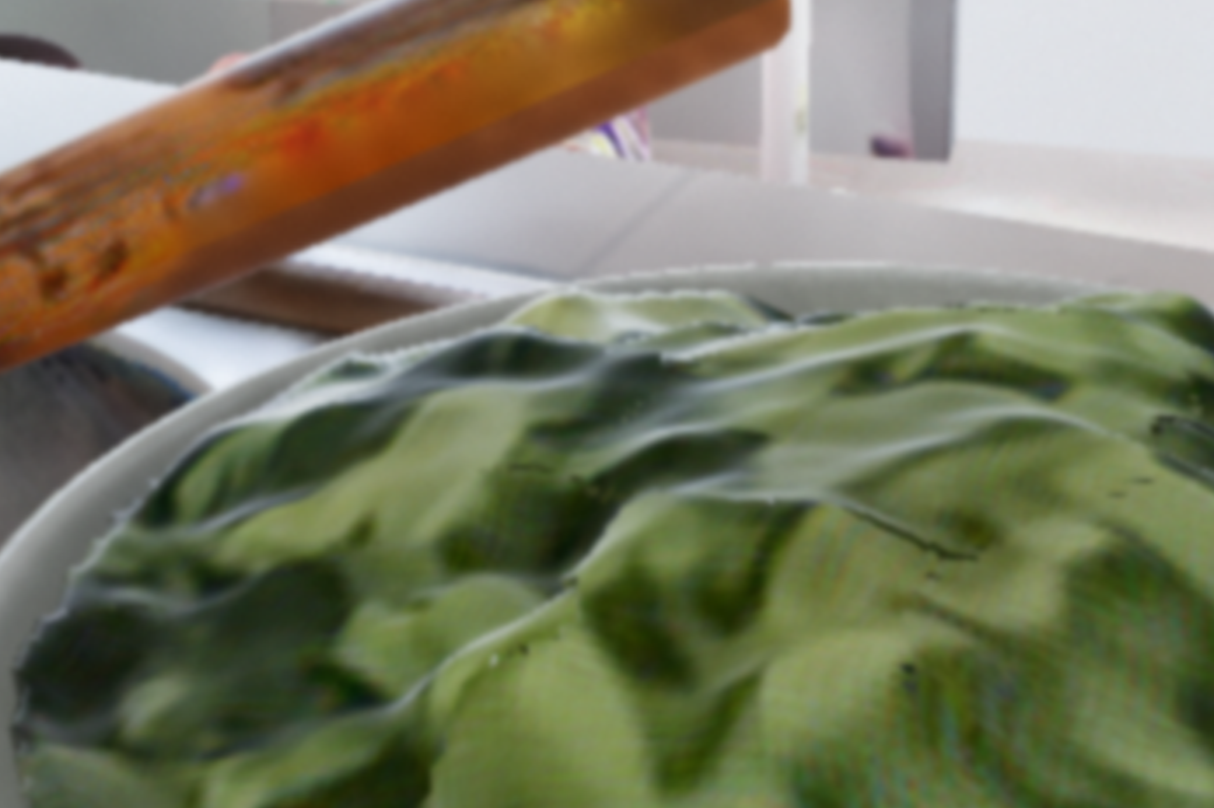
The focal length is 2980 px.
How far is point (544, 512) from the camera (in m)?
0.251
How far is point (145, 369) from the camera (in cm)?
48.5
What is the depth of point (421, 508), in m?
0.253
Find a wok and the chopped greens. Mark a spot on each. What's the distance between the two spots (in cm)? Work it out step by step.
Wok: pixel (141, 176), depth ≈ 45.9 cm
Chopped greens: pixel (1019, 407), depth ≈ 25.1 cm
Offset across the image ≈ 13.6 cm
Depth offset = 45.9 - 25.1 = 20.8 cm
Total distance = √(offset across the image² + depth offset²) = √(13.6² + 20.8²) = 24.9 cm
